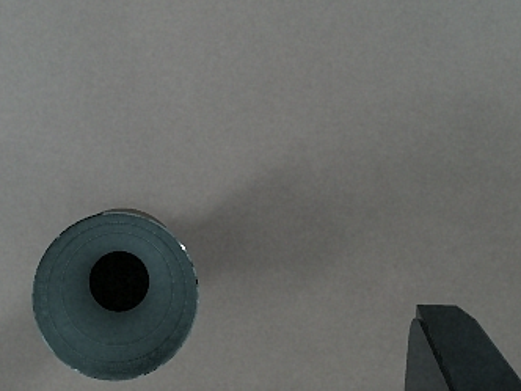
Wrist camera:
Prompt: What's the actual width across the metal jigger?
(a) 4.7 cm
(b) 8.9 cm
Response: a

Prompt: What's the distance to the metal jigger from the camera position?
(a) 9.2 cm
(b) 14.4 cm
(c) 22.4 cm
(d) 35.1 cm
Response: d

